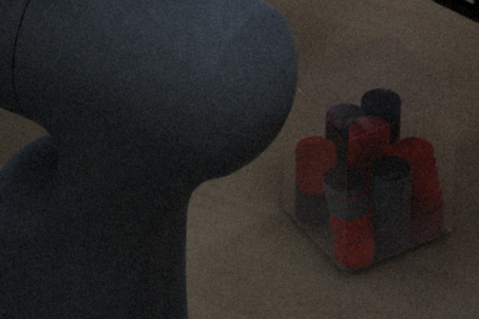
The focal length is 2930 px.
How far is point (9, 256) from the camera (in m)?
1.617
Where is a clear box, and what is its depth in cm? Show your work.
Position in the image: (344, 121)
Opposite edges: (370, 41), (370, 264)
Apparent size = 264 − 41 = 223 px
Actual size ≈ 14.6 cm
Depth = focal length × actual size ÷ apparent size = 2930 × 14.6 ÷ 223 = 191.8 cm
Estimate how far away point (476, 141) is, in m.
2.016
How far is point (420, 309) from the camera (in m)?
1.890
